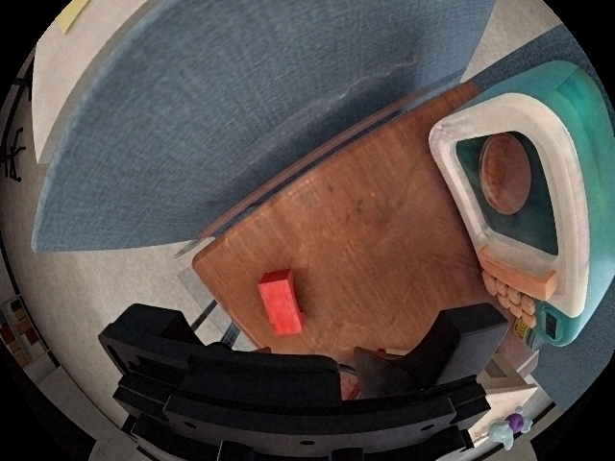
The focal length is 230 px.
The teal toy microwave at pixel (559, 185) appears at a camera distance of 60 millimetres.
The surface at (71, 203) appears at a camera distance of 106 millimetres.
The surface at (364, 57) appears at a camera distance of 174 millimetres.
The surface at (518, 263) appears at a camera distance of 131 millimetres.
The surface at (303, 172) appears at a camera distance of 383 millimetres.
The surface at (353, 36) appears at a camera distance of 142 millimetres.
